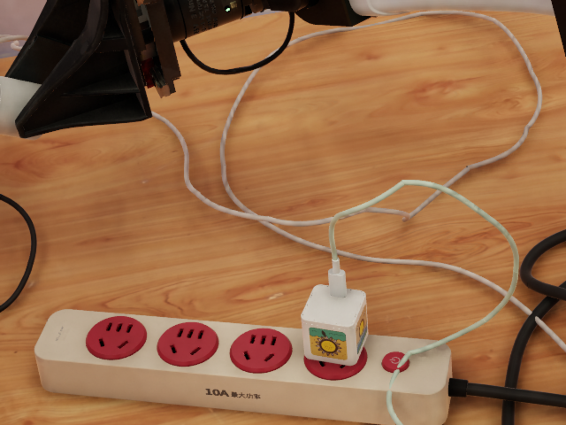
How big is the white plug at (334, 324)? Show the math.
Physical size ≈ 6.3 cm
Edges: (334, 260), (334, 363)
Apparent size = 363 - 260 = 103 px
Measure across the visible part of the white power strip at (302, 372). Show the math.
Physical size ≈ 25.9 cm
Edges: (34, 350), (466, 387)
Apparent size = sqrt((466 - 34)^2 + (387 - 350)^2) = 434 px
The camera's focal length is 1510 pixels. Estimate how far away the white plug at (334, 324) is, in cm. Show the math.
Depth = focal length * physical size / apparent size = 1510 * 6.3 / 103 = 92.4 cm
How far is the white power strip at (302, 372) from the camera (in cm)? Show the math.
Depth = focal length * physical size / apparent size = 1510 * 25.9 / 434 = 90.1 cm
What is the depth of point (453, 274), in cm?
98.3
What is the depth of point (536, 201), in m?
1.036
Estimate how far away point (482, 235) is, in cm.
101.2
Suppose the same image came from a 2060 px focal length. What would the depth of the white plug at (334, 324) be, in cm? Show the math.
Depth = focal length * physical size / apparent size = 2060 * 6.3 / 103 = 126.0 cm
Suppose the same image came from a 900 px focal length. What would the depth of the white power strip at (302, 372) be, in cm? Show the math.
Depth = focal length * physical size / apparent size = 900 * 25.9 / 434 = 53.7 cm
